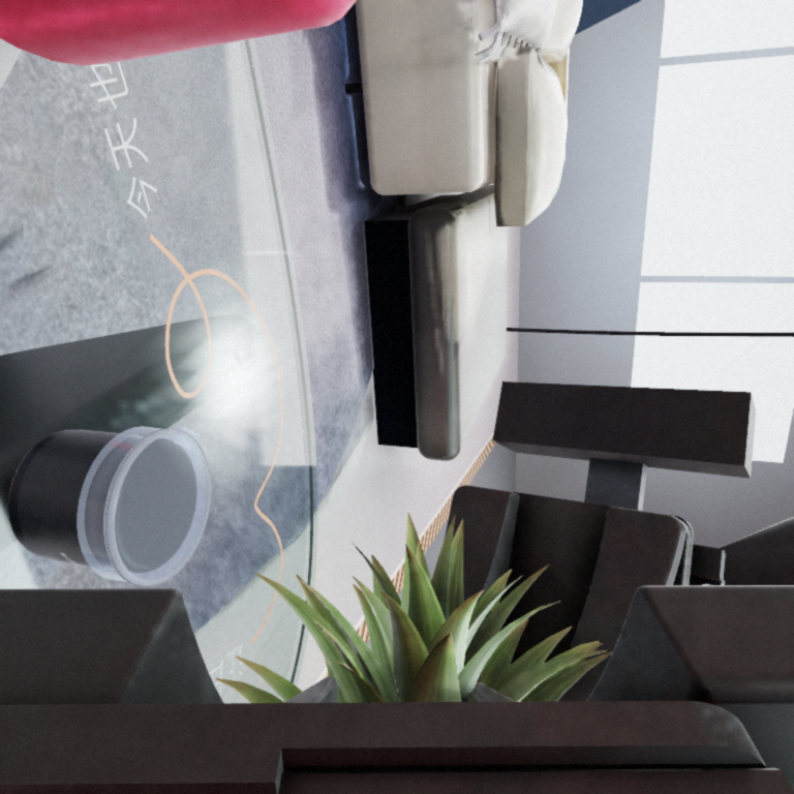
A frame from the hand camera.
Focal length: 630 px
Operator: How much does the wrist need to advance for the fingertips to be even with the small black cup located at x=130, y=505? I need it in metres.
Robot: ~0.109 metres.
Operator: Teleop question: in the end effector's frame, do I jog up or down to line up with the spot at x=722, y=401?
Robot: Up.
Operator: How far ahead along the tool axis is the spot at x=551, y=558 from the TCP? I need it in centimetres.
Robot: ~5.3 centimetres.
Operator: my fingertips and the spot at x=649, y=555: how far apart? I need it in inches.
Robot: ~3.1 inches.
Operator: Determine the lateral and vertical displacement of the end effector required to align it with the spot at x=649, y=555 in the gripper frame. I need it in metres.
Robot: 0.070 metres right and 0.015 metres up.
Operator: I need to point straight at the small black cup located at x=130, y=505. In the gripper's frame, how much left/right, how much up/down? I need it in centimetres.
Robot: 10.8 centimetres left and 2.2 centimetres down.
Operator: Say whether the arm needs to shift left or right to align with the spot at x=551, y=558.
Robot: Right.
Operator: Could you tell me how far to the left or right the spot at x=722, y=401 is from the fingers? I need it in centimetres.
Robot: 11.1 centimetres right.
